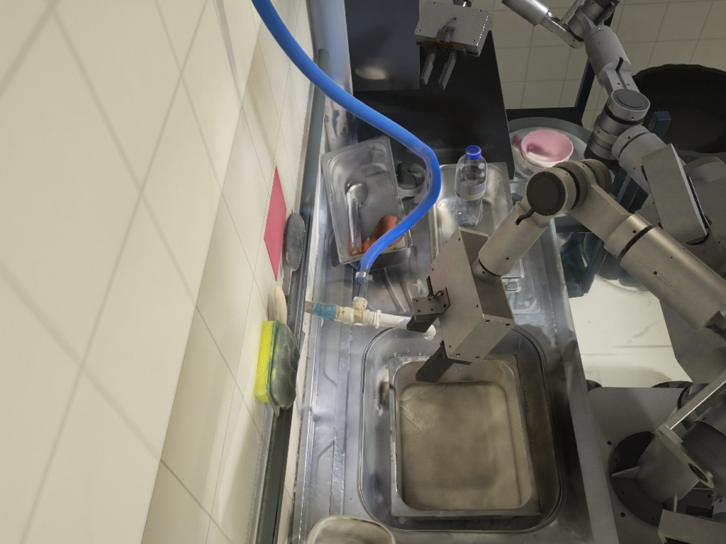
Give me the range from the camera to pixel (373, 31). Answer in inches. Answer in JSON.
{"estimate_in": 67.0}
Estimate the distance that separates the pipe tap at (357, 311) and the steel rectangular container at (433, 456). Answer in inches. Answer in JSON.
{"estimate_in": 16.7}
From where this photo was taken, how far away is the blue hose at (325, 83), in inches? Answer in JSON.
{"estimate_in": 33.4}
Judge whether the steel rectangular container at (433, 456) lies more than 90 in away from the camera. Answer in JSON.
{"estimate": false}
The pink bowl at (550, 142) — depth, in inches? Answer in JSON.
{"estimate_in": 85.1}
